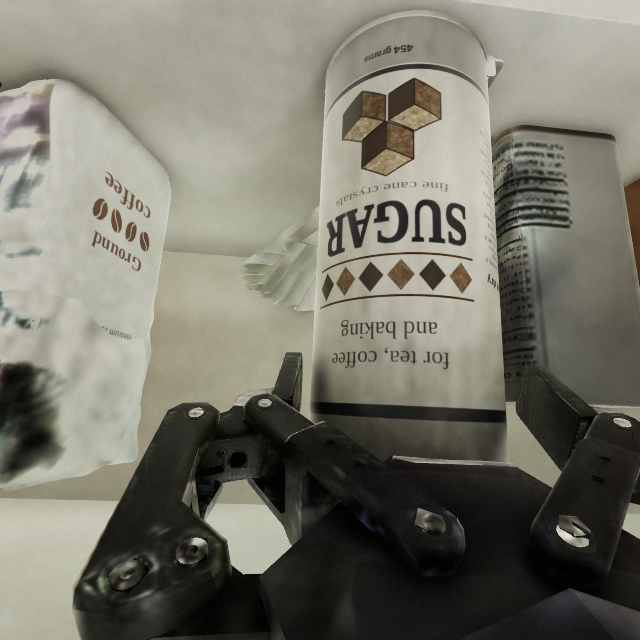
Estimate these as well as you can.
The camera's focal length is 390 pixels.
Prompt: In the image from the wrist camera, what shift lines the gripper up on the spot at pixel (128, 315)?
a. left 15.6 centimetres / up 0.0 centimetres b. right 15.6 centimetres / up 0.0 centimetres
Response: a

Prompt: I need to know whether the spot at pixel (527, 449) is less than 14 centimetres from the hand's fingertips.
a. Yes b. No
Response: b

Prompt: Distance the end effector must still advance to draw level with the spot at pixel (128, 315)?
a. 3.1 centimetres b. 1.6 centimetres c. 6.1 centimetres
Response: c

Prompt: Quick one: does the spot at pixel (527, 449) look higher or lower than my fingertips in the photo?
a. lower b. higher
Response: a

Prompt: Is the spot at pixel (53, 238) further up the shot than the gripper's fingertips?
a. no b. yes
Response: b

